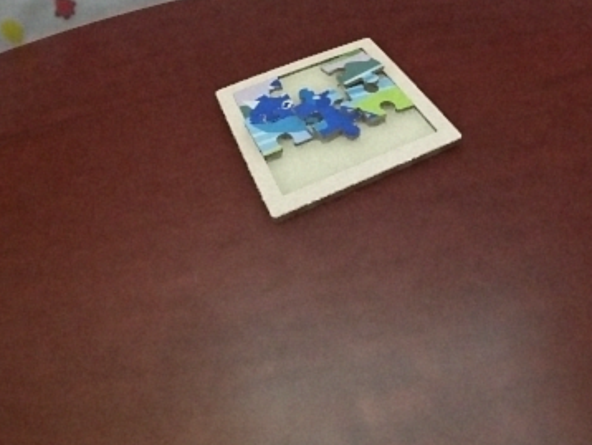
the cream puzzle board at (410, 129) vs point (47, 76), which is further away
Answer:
point (47, 76)
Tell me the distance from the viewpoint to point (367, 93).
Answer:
26.4 cm
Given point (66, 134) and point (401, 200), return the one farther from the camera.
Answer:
point (66, 134)
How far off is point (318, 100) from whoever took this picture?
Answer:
26.6 cm
